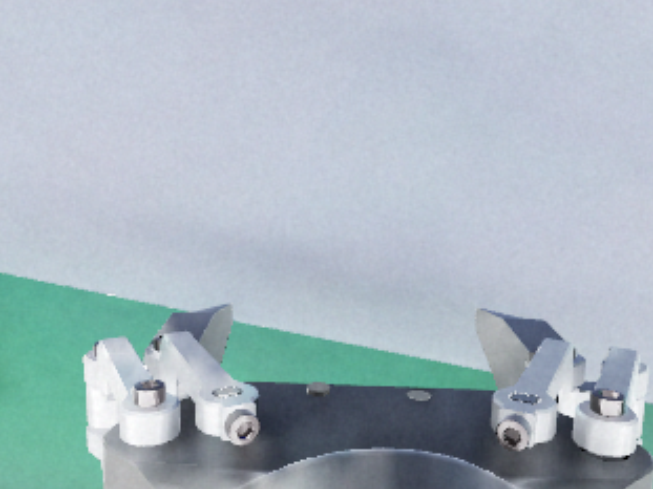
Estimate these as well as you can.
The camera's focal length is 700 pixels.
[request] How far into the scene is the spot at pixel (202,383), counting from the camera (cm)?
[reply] 12.7
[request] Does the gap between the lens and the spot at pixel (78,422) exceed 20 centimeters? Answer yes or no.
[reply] yes
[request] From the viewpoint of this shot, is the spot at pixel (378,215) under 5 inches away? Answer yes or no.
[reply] no
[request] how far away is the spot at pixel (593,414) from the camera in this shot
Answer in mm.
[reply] 117
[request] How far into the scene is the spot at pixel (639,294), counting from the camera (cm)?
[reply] 29.9
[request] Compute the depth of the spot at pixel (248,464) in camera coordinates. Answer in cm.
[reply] 11.0
